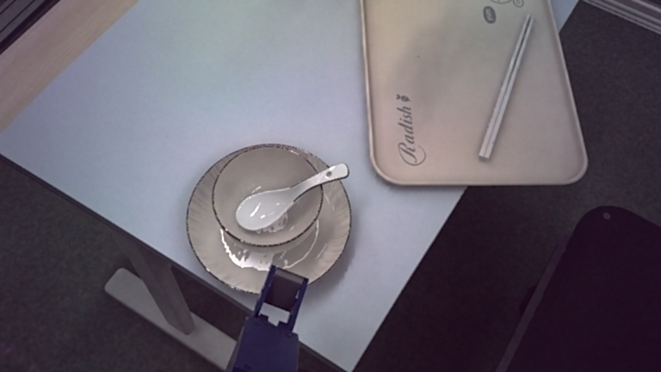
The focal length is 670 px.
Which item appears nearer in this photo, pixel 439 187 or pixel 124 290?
pixel 439 187

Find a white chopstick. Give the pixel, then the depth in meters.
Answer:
[507,96], 0.842 meters

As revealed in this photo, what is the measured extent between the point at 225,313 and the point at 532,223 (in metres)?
0.717

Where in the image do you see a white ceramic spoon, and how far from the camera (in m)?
[264,202], 0.731 m

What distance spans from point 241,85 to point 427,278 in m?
0.761

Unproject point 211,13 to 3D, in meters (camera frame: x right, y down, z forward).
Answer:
(-0.160, -0.231, 0.893)

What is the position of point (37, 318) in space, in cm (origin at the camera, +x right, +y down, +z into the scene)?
(-59.9, 27.0, 136.2)

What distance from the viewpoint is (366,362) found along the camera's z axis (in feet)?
4.459

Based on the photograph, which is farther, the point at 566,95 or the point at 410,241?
the point at 566,95

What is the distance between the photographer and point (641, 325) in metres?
1.028

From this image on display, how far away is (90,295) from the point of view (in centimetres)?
139.0

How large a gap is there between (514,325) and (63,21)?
1044 millimetres

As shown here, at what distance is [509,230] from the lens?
1.513 metres

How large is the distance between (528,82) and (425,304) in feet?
2.233

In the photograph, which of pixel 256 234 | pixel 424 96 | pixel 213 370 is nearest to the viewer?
pixel 256 234

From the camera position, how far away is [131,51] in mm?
857

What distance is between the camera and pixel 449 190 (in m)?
0.790

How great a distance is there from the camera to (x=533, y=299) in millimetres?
1139

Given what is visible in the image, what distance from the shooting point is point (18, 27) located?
1678 millimetres
